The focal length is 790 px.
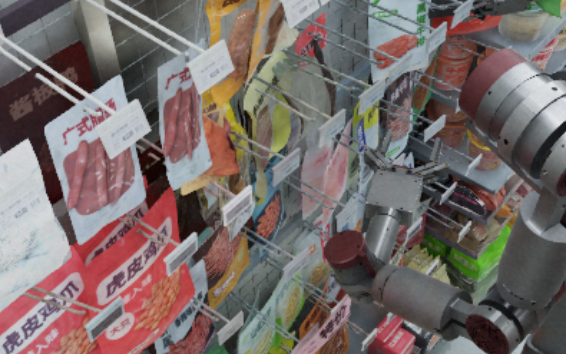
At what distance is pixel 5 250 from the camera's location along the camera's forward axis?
929mm

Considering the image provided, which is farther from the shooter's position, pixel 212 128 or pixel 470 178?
pixel 470 178

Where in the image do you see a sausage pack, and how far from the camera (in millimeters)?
[182, 125], 1042 millimeters

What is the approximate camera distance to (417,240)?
259.0 centimetres

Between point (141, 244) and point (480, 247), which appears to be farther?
point (480, 247)

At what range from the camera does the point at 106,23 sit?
119.0 cm

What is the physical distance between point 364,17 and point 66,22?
0.866 m

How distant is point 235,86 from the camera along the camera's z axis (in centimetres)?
118.3

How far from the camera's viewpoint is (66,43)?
118.9 cm

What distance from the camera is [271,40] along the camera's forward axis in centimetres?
118.3

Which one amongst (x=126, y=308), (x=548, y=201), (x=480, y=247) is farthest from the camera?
(x=480, y=247)

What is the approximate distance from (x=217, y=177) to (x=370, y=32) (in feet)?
1.868

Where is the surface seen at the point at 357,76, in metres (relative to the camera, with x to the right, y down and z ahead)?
(0.173, -0.232, 1.814)

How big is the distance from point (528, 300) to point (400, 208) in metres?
0.359

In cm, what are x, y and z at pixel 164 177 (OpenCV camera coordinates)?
(-18.6, 0.0, 123.9)

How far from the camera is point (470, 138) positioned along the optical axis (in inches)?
89.17

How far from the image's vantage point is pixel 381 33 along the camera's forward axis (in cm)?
162.4

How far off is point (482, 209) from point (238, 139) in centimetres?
124.3
